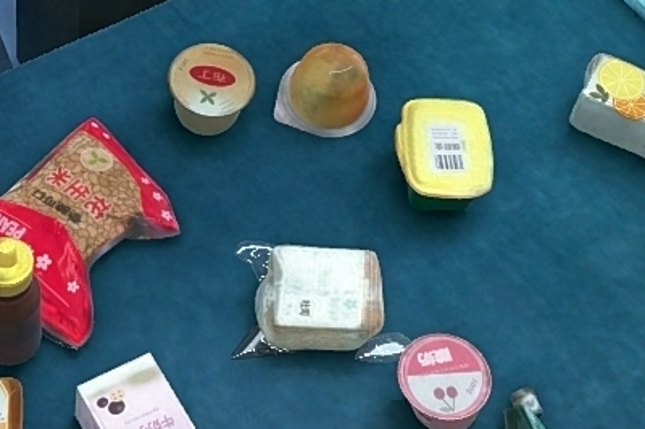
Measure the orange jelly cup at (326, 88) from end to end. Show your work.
True size ≈ 8.7 cm
Opposite edges: (282, 78), (375, 101)
Size in the image = sqrt((375 - 282)^2 + (101 - 78)^2) = 96 px
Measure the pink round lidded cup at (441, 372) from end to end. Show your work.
True size ≈ 8.0 cm
Opposite edges: (421, 337), (470, 422)
Size in the image = sqrt((470 - 421)^2 + (422 - 337)^2) = 98 px
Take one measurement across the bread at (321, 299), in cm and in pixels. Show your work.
True size ≈ 8.4 cm
Opposite edges: (320, 349), (323, 248)
Size in the image = sqrt((323 - 320)^2 + (349 - 248)^2) = 101 px
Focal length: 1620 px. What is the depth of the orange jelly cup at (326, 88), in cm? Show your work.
Depth = focal length * true size / size in the image = 1620 * 8.7 / 96 = 146.8 cm
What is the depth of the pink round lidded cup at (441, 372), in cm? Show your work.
Depth = focal length * true size / size in the image = 1620 * 8.0 / 98 = 132.2 cm
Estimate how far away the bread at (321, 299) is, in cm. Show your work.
Depth = focal length * true size / size in the image = 1620 * 8.4 / 101 = 134.7 cm
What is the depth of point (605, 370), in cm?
135.8
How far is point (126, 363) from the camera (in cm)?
126.9
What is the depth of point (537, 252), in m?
1.41
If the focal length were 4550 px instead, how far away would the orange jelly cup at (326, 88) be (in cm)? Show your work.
Depth = focal length * true size / size in the image = 4550 * 8.7 / 96 = 412.3 cm
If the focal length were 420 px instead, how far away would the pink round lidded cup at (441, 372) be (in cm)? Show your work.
Depth = focal length * true size / size in the image = 420 * 8.0 / 98 = 34.3 cm
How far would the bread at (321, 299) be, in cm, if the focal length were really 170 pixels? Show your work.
Depth = focal length * true size / size in the image = 170 * 8.4 / 101 = 14.1 cm
